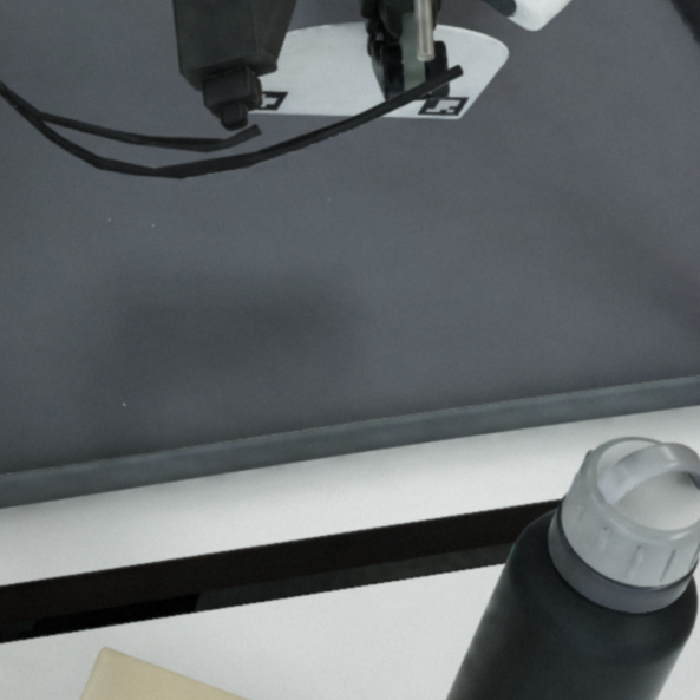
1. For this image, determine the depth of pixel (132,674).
~1.31 m
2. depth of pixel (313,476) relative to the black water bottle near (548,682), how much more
~0.29 m
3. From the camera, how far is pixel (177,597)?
~1.70 m
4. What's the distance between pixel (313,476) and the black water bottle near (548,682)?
~0.31 m
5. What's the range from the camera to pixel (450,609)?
~1.45 m
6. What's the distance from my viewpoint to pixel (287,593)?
~2.34 m
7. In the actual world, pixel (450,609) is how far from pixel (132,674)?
~0.20 m
